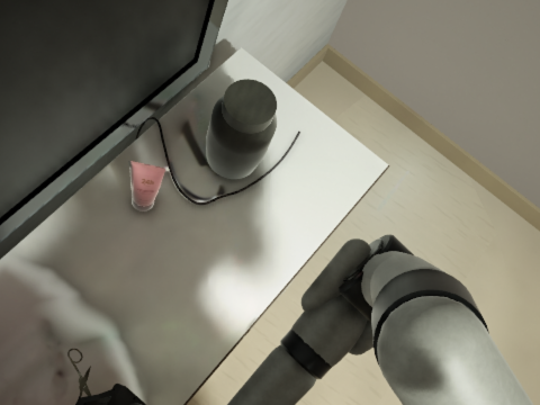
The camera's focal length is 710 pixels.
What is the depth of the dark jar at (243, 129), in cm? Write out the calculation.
Actual span: about 10.2 cm
Edge pixels: (210, 118), (272, 139)
Span in pixels = sqrt((272 - 210)^2 + (139 - 118)^2) = 65 px
Depth = focal length * actual span / span in pixels = 710 * 10.2 / 65 = 111.4 cm
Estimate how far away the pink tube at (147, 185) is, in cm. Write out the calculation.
Actual span: about 4.6 cm
Edge pixels: (130, 182), (159, 188)
Span in pixels = sqrt((159 - 130)^2 + (188 - 182)^2) = 30 px
Depth = focal length * actual span / span in pixels = 710 * 4.6 / 30 = 108.9 cm
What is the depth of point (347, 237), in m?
2.044
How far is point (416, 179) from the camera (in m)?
2.177
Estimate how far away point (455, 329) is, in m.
0.497
